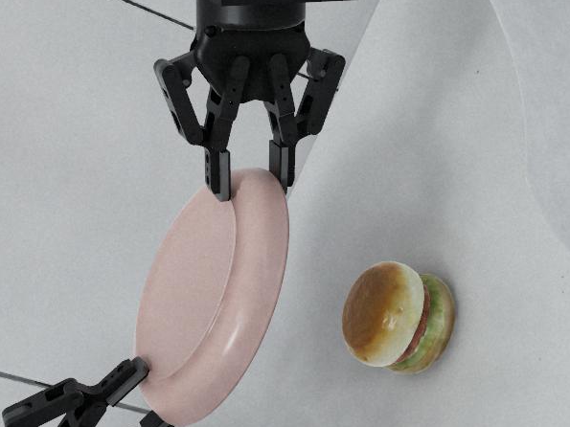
From the lens, the spot at [359, 296] is about 84.9 centimetres away.
The range from the camera to the pink plate located at [208, 260] is 76.2 centimetres.
Comparing the hamburger located at [388, 326] and the spot at [43, 164], the more distant object is the spot at [43, 164].
The spot at [94, 356] sits 112.7 centimetres from the camera.
The 3D distance between the spot at [359, 296] and the pink plate located at [208, 260] comes to 14.7 centimetres.
The 3D distance between the spot at [198, 115] and the hamburger located at [388, 326] comes to 37.0 centimetres.
Looking at the spot at [471, 74] and the spot at [198, 115], the one further back is the spot at [198, 115].
The depth of the spot at [11, 26] is 99.4 centimetres.
